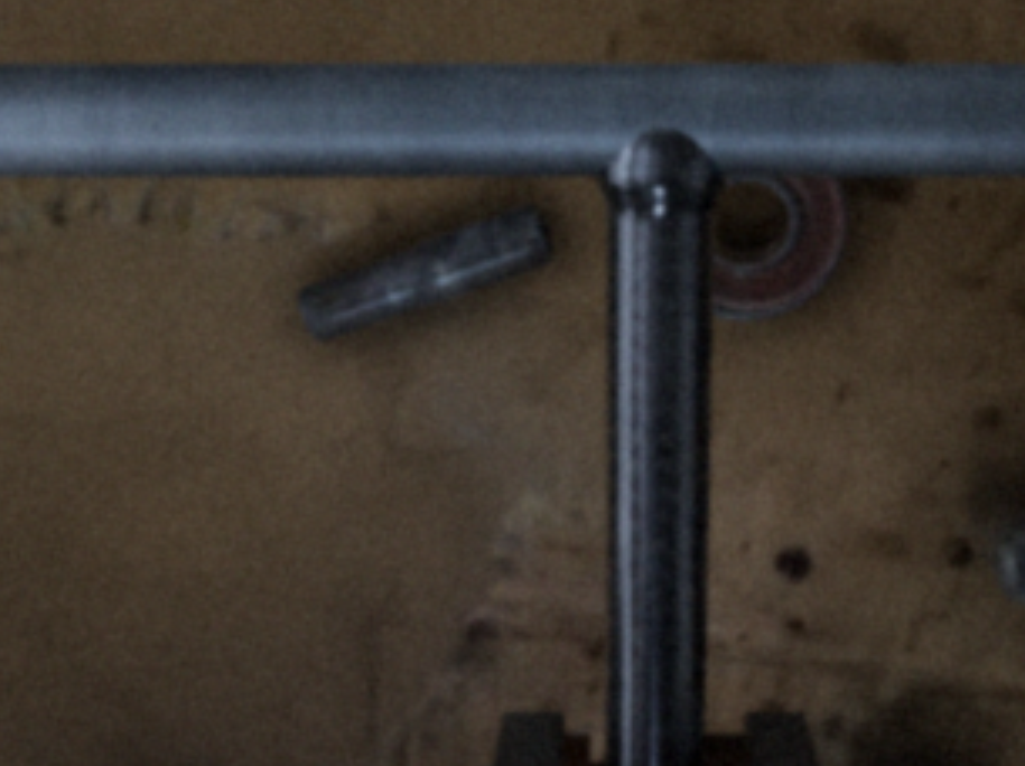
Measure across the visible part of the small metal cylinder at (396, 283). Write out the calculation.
Actual size ≈ 5.3 cm
Endpoints: (302, 317), (547, 230)
Size in the image = sqrt((547 - 302)^2 + (317 - 230)^2) = 260 px
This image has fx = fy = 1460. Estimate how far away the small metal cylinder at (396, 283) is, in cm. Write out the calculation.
Distance from the camera = focal length * actual size / size in the image = 1460 * 5.3 / 260 = 29.8 cm
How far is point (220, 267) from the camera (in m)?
0.307
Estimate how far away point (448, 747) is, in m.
0.339
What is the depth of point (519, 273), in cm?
29.5
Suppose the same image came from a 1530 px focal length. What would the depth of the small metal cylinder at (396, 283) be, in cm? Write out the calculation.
Distance from the camera = focal length * actual size / size in the image = 1530 * 5.3 / 260 = 31.2 cm
